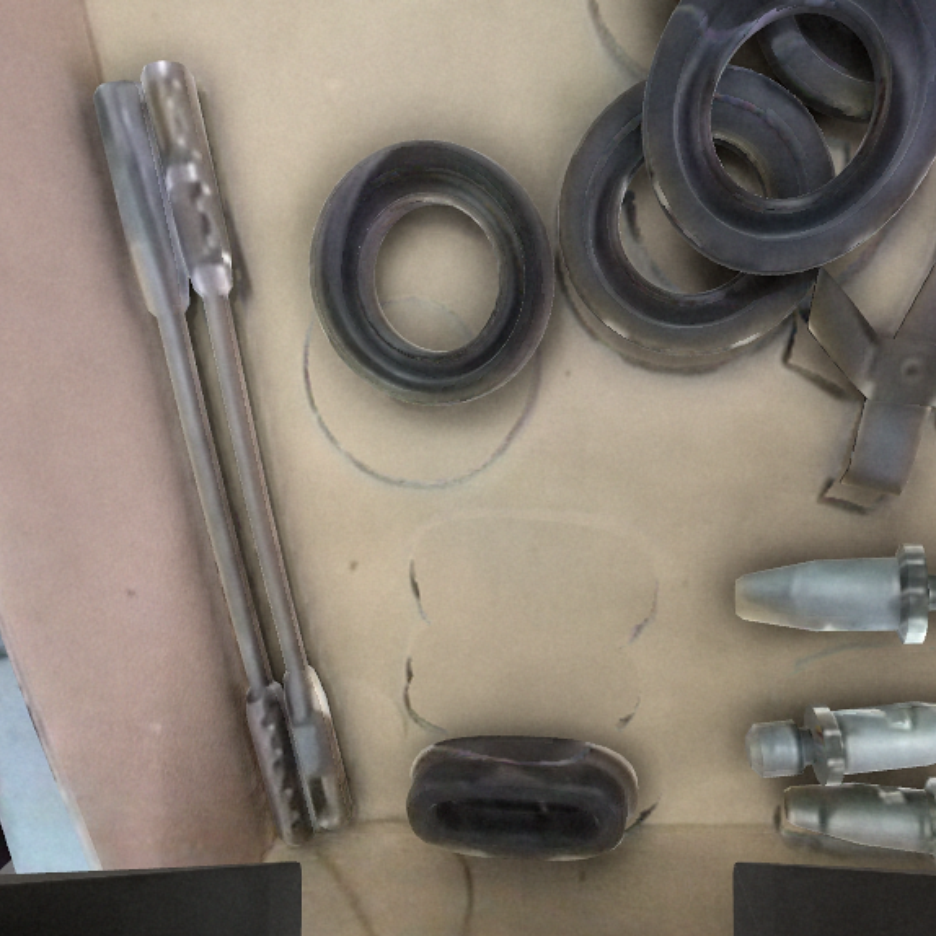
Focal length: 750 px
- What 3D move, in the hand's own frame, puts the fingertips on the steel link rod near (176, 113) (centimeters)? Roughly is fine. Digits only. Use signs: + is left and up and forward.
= (+6, +13, +2)
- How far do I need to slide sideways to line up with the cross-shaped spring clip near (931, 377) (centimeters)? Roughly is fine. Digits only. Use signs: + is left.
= -7
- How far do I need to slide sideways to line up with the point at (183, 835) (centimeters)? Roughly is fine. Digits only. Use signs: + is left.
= +7
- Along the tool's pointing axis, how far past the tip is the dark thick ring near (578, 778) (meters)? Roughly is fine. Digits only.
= 0.04
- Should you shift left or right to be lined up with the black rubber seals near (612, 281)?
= right
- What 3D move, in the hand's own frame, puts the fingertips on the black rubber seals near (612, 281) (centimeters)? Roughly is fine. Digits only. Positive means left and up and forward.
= (-2, +10, +2)
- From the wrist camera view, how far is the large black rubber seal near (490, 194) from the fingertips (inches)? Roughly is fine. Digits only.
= 4
